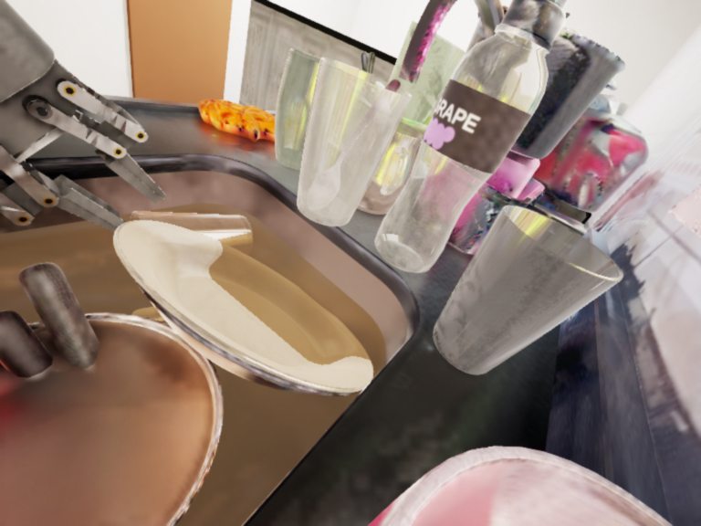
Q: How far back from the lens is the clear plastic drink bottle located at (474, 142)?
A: Around 8.5 inches.
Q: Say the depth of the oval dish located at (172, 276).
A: Around 9.2 inches.
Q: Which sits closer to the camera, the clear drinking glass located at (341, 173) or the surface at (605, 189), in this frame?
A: The clear drinking glass located at (341, 173).
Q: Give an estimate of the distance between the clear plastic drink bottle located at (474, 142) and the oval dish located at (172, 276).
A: Around 9.8 inches.
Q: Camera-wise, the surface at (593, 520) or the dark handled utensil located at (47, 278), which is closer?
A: The surface at (593, 520).
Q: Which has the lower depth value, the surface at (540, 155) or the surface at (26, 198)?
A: The surface at (26, 198).
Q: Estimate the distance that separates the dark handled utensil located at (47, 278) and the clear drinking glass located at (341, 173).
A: Around 8.1 inches.
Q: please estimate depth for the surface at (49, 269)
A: Around 6.3 inches.
